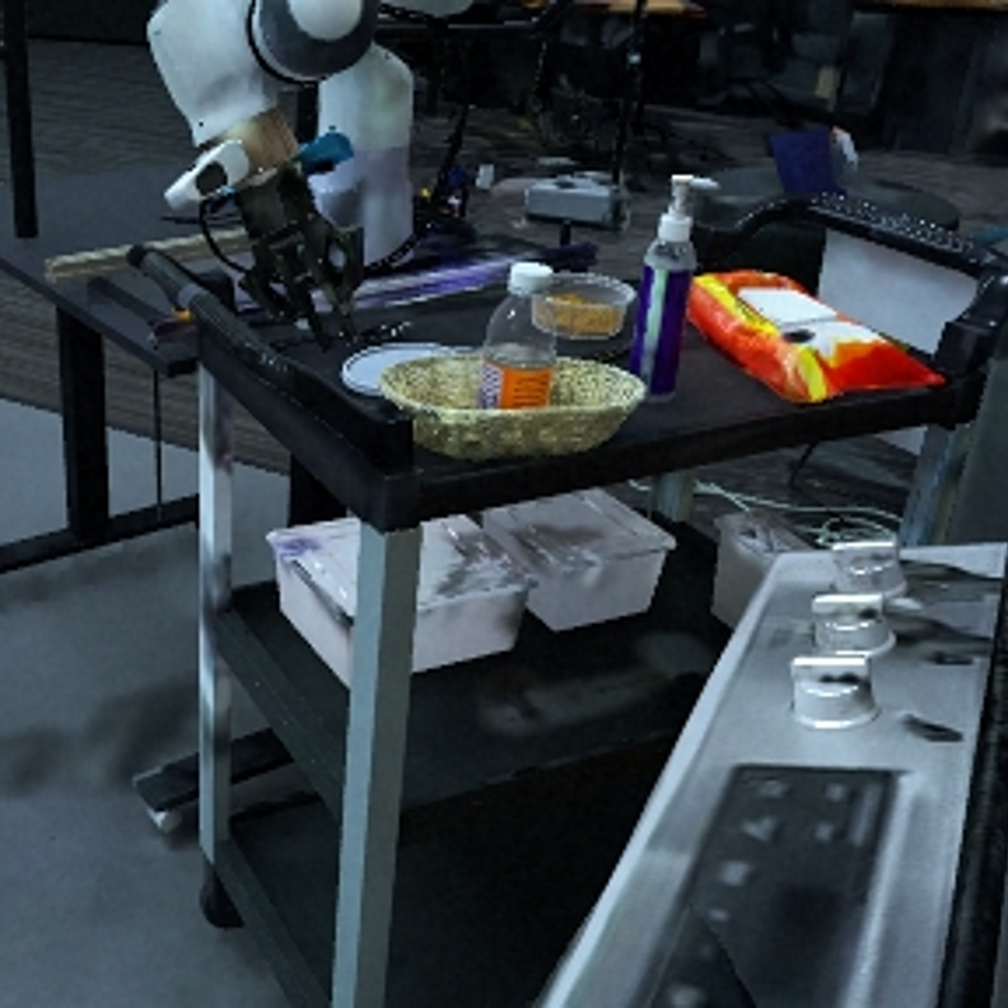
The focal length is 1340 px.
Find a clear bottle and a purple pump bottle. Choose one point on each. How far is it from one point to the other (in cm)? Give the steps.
Clear bottle: at (530, 372), depth: about 112.6 cm
Purple pump bottle: at (670, 271), depth: about 121.7 cm
Offset across the image: about 17.3 cm
Depth offset = 121.7 - 112.6 = 9.1 cm
Total distance = sqrt(offset across the image^2 + depth offset^2) = sqrt(17.3^2 + 9.1^2) = 19.5 cm
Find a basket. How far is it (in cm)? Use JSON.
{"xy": [481, 439], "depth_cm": 111.1}
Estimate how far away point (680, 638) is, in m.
1.544
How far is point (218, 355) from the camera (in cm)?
135.1
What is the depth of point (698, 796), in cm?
61.2
